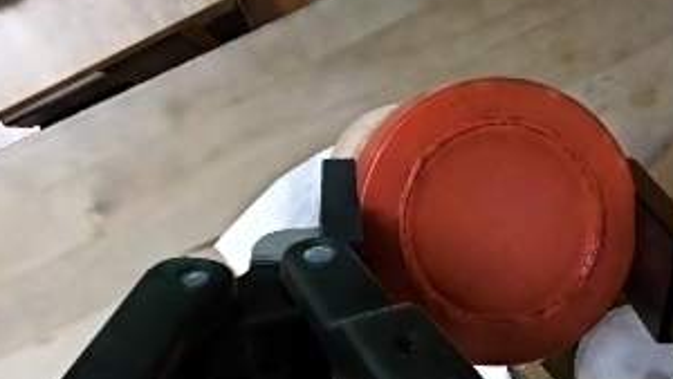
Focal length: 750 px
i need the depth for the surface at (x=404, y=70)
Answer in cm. Approximately 37.4 cm
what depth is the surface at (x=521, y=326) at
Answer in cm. Approximately 14.4 cm
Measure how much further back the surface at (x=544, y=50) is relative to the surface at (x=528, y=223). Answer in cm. Approximately 23.0 cm
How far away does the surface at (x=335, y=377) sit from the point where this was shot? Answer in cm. Approximately 10.3 cm
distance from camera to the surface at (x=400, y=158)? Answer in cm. Approximately 14.2 cm
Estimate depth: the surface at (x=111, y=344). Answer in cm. Approximately 10.0 cm
